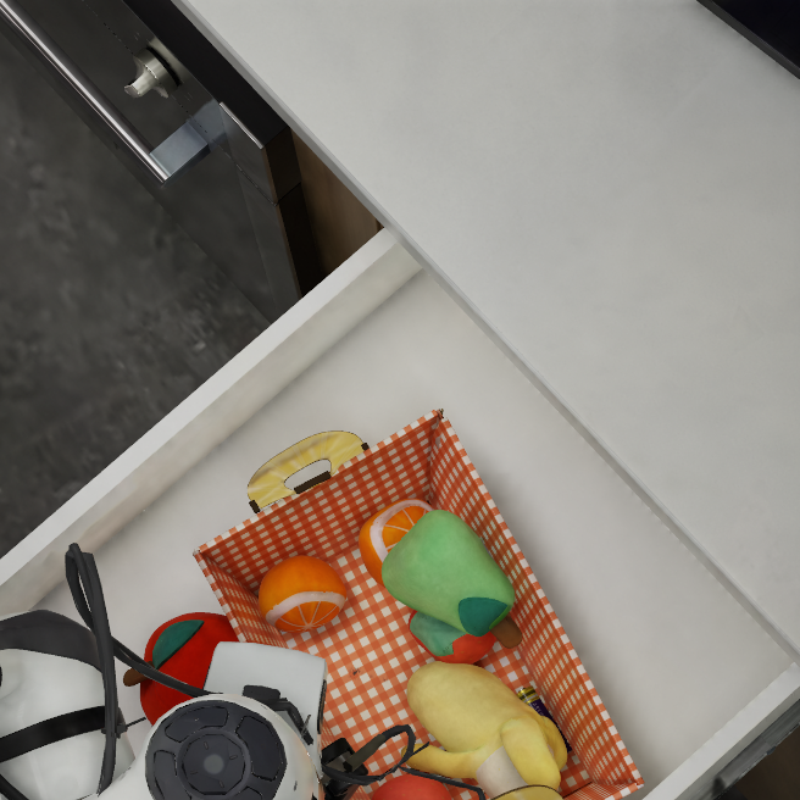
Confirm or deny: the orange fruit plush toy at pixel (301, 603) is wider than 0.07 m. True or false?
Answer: False.
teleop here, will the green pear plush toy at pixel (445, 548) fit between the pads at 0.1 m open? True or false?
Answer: True.
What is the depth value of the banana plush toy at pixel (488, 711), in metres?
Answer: 2.0 m.
